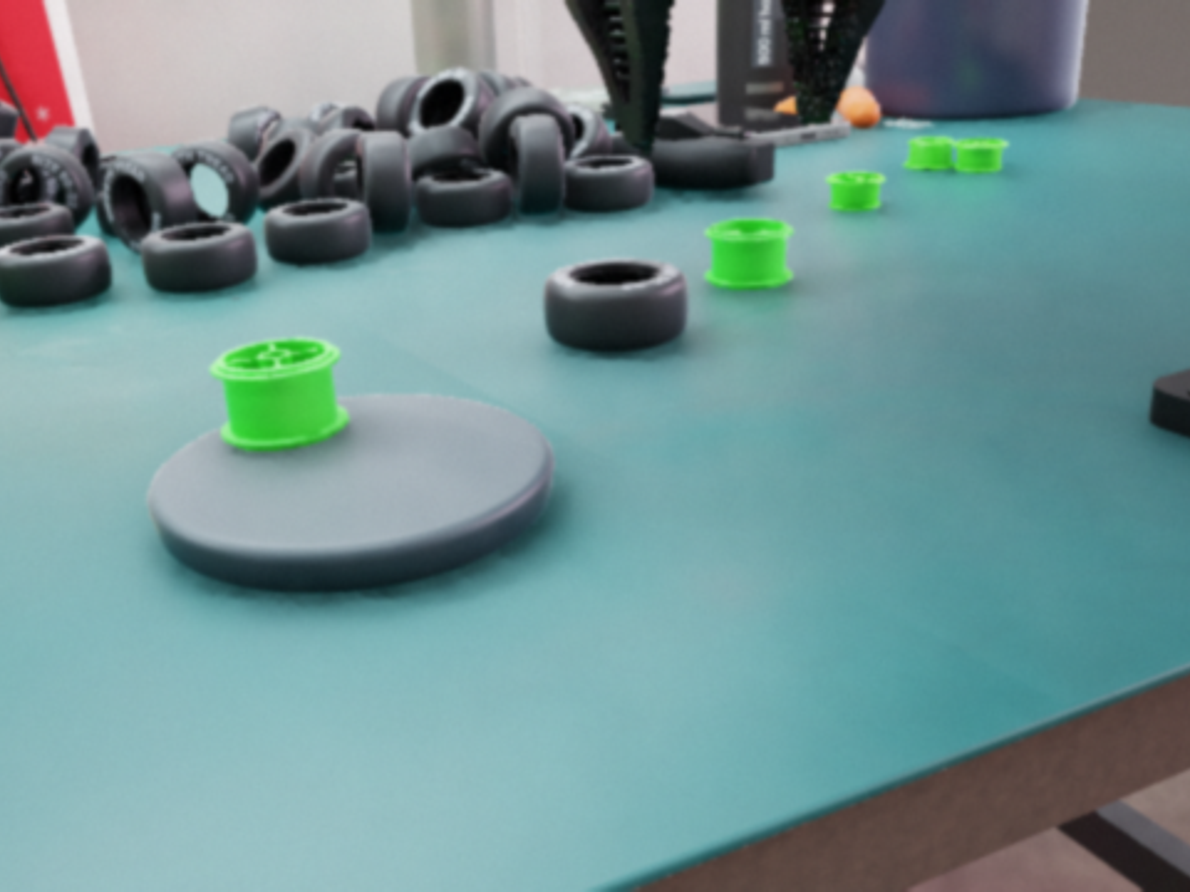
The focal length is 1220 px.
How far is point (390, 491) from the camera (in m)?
0.289
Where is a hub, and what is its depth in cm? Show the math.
Location: (762, 246)
Edge pixels: (711, 253), (785, 253)
Span in the image = 785 - 711 = 74 px
Real span ≈ 2.8 cm
Distance = focal length × real span / span in the image = 1220 × 2.8 / 74 = 46.2 cm
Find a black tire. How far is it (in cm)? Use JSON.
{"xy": [75, 281], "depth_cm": 52.5}
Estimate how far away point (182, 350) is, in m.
0.457
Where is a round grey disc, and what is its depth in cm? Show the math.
Location: (407, 506)
Edge pixels: (151, 519), (552, 468)
Span in the image = √((552 - 151)² + (519 - 468)²) = 404 px
Real span ≈ 9.6 cm
Distance = focal length × real span / span in the image = 1220 × 9.6 / 404 = 29.0 cm
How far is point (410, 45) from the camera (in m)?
1.071
